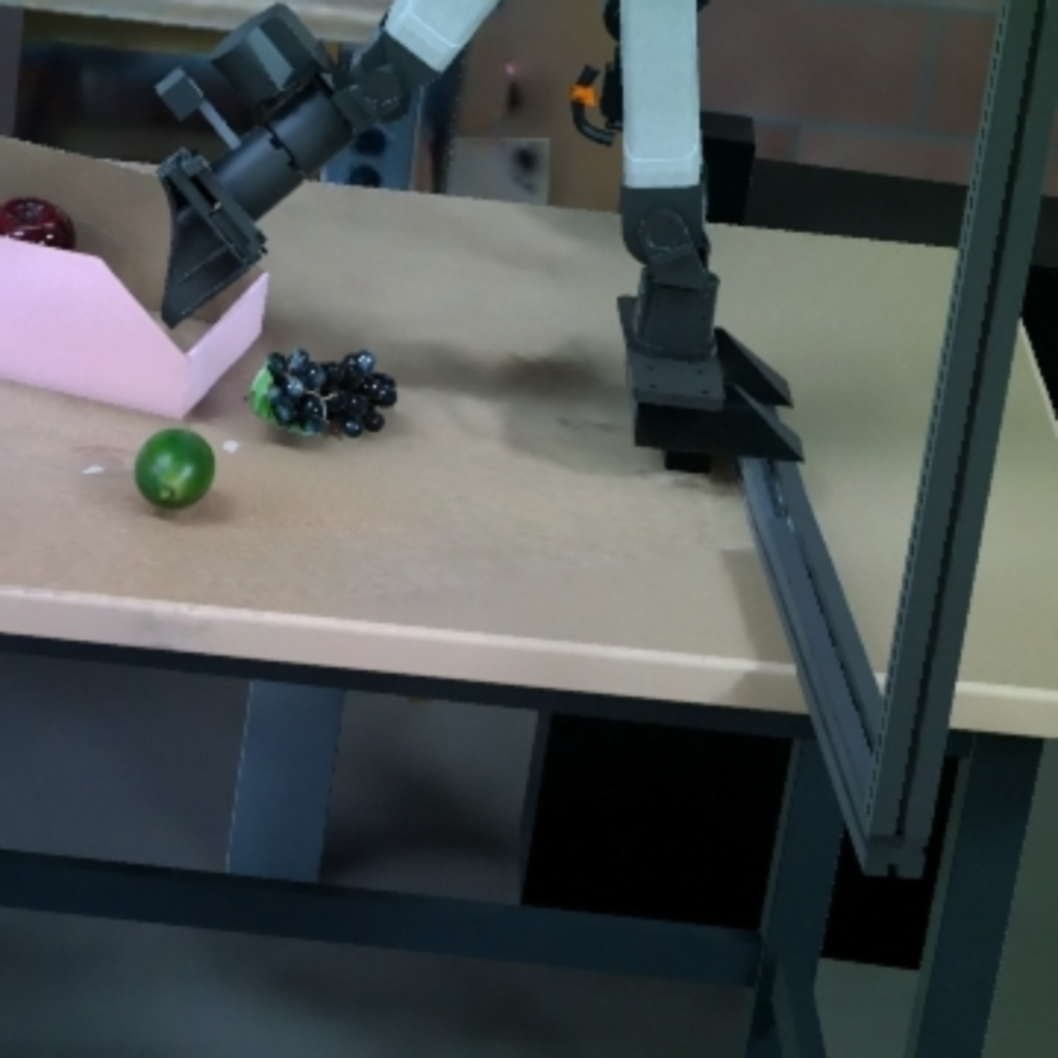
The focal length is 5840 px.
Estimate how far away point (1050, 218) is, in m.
5.226
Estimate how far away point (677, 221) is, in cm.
442.6
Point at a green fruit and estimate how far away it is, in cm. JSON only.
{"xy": [171, 480], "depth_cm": 428.0}
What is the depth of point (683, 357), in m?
4.482
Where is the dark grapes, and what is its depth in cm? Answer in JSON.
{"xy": [342, 398], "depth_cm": 446.7}
